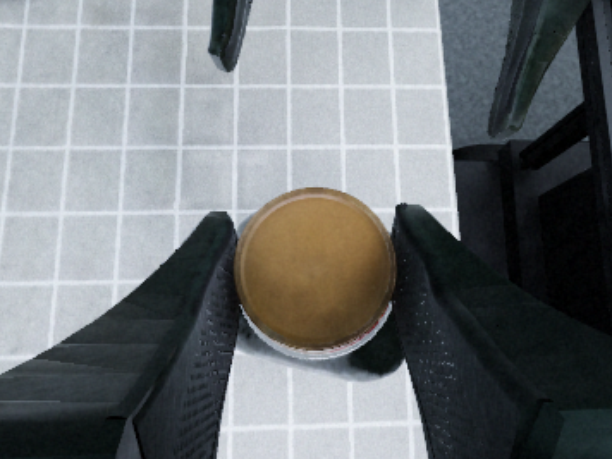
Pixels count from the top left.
Question: What distance is pixel (114, 78) from the camera at in centimeters?
Answer: 40.4 centimetres

Question: How distant is pixel (43, 143) from pixel (138, 195) in centimeters?
Answer: 7.8 centimetres

Question: From where this photo was taken, how far away is pixel (341, 281) in centimeters?
Answer: 10.6 centimetres

Question: What's nearer the camera in this picture, pixel (279, 296) or pixel (12, 159)?
Answer: pixel (279, 296)

Question: depth from camera for pixel (138, 195)
Measure in centimeters.
Answer: 38.8 centimetres

